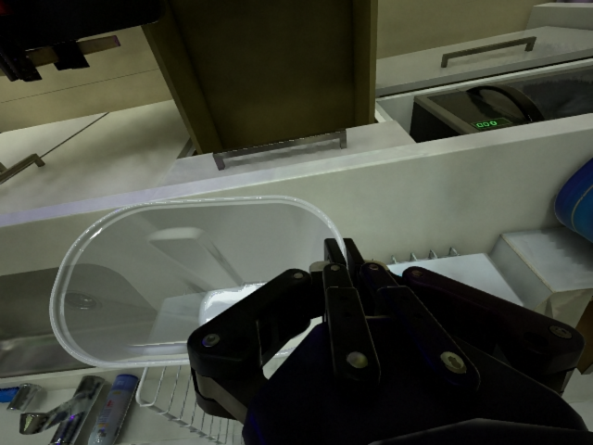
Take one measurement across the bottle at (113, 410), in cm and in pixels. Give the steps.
Real size: about 6.4 cm
Opposite edges: (103, 406), (125, 416)
Size in pixels = sqrt((125 - 103)^2 + (416 - 406)^2) = 24 px
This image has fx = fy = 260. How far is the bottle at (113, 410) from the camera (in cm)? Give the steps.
Depth = focal length * real size / size in pixels = 260 * 6.4 / 24 = 69.3 cm
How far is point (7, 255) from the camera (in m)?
0.436
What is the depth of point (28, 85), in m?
1.016
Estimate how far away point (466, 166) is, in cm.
36.0
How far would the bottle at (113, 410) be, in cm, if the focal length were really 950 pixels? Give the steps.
Depth = focal length * real size / size in pixels = 950 * 6.4 / 24 = 253.3 cm
